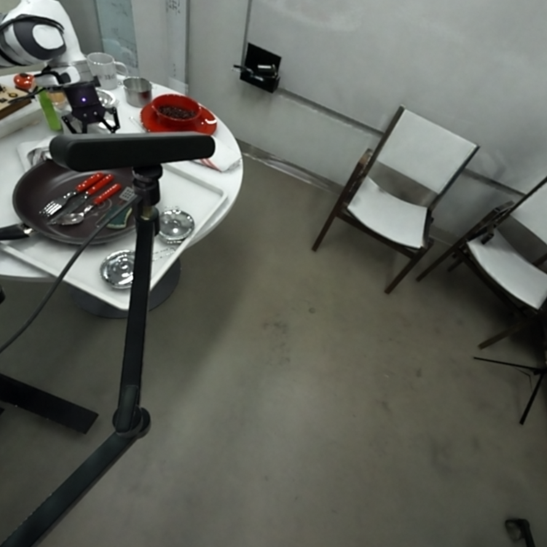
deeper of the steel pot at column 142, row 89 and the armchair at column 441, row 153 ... The armchair.
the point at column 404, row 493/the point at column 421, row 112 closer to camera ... The point at column 404, row 493.
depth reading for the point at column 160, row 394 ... 133 cm.
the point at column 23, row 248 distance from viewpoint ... 74 cm.
